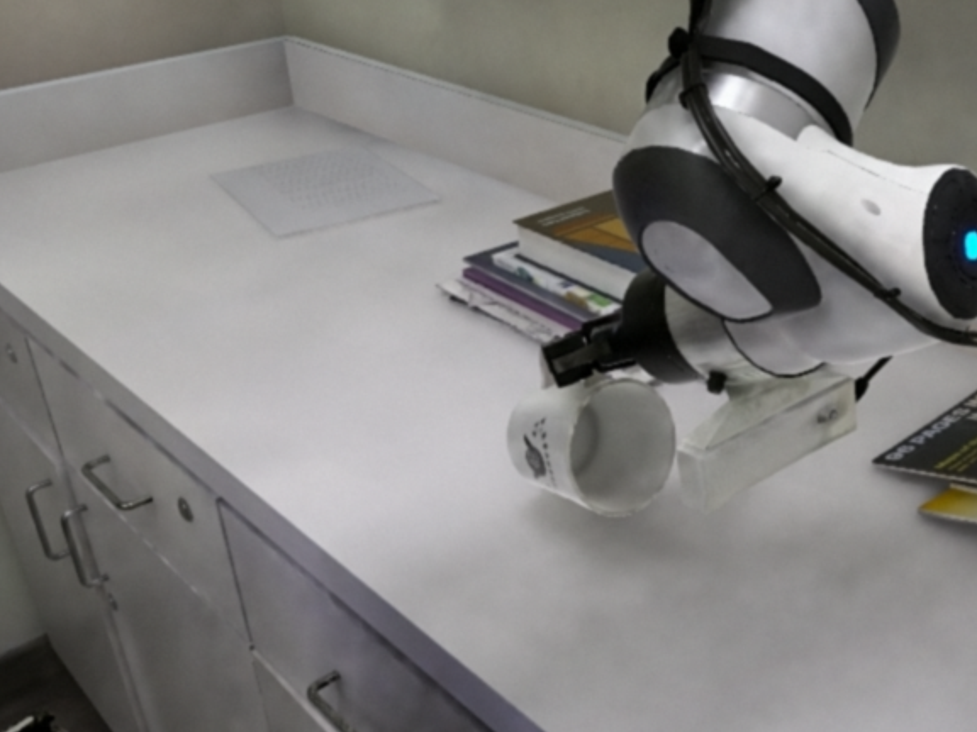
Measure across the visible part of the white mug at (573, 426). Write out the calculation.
True size ≈ 11.9 cm
Endpoints: (517, 402), (671, 469)
Apparent size = √((671 - 517)² + (469 - 402)²) = 168 px
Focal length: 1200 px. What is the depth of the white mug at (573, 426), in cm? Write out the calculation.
Distance = focal length · true size / apparent size = 1200 · 11.9 / 168 = 85.0 cm
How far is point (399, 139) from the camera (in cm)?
170.6
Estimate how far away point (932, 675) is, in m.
0.739
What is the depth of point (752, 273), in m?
0.532
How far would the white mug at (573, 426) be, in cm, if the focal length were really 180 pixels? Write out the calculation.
Distance = focal length · true size / apparent size = 180 · 11.9 / 168 = 12.8 cm
